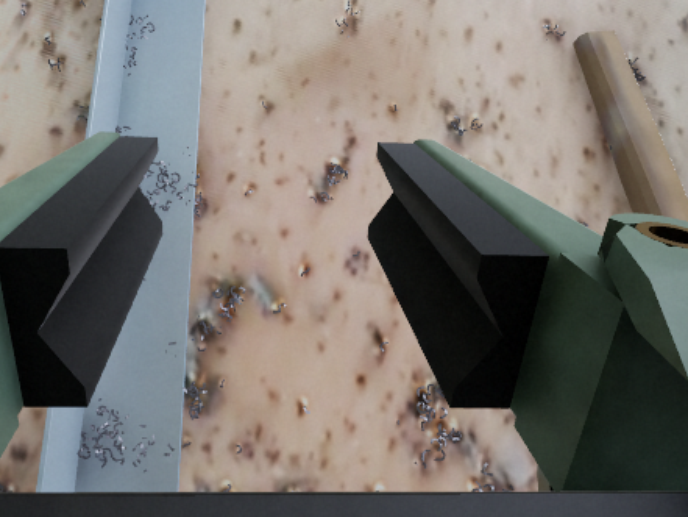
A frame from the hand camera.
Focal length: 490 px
Relative to the camera, the blue-grey angle strip @ 136,370 sits at a depth of 14.6 centimeters.
Relative to the camera, the spot at pixel 529,261 sits at a depth of 5.7 centimeters.
Relative to the camera, the spot at pixel 317,61 sits at a depth of 18.1 centimeters.
